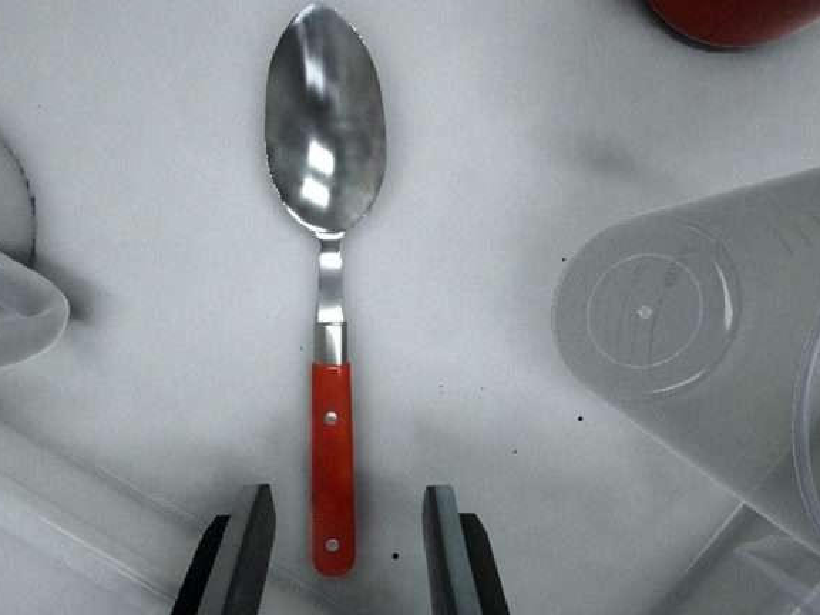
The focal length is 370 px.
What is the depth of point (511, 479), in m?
0.145
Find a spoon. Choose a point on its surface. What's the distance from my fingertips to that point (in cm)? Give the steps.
Where the fingertips would meet: at (349, 495), depth ~ 10.6 cm
Spoon: at (340, 165), depth ~ 12.8 cm
Ahead = object depth - fingertip depth = 12.8 - 10.6 = 2.2 cm
Right of the fingertips ~ -0.4 cm
Down from the fingertips ~ -10.4 cm
Total distance = sqrt(ahead**2 + right**2 + down**2) = sqrt(2.2**2 + (-0.4)**2 + (-10.4)**2) = 10.6 cm
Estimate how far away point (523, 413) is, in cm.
14.2
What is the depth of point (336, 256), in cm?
13.0
